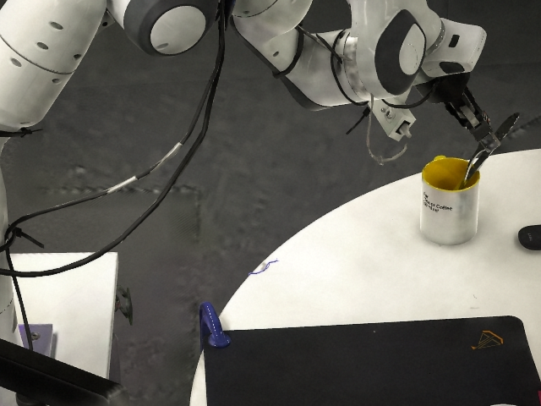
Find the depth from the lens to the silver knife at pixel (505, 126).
Looks like 3.09 m.
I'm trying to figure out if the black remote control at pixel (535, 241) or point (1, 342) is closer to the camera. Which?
Point (1, 342) is the nearer one.
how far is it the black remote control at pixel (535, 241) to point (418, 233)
It's about 0.17 m.
